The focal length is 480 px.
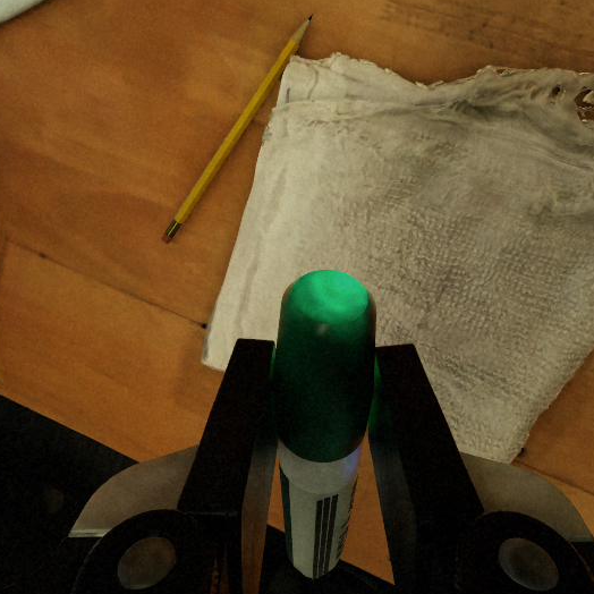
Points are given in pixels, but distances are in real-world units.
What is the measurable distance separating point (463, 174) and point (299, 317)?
23.2cm

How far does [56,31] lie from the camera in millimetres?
321

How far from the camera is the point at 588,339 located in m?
0.27

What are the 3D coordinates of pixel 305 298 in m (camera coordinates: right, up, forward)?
(0.001, 0.000, 0.068)

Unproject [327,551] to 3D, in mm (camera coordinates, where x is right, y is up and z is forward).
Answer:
(8, -64, 125)

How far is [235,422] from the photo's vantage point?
0.06 metres

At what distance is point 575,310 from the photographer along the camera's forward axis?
0.888ft

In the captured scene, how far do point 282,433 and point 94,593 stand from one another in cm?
4.8

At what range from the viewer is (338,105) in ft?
0.91

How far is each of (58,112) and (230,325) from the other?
0.646 ft

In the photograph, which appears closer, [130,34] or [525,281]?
[525,281]

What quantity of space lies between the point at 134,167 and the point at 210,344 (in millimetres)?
136

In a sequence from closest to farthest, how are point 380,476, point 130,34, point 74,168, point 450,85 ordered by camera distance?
1. point 380,476
2. point 450,85
3. point 130,34
4. point 74,168

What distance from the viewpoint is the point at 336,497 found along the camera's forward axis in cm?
10.0

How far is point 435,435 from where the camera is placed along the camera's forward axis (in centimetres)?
6.2

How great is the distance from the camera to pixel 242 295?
326 millimetres

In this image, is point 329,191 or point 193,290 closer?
point 329,191
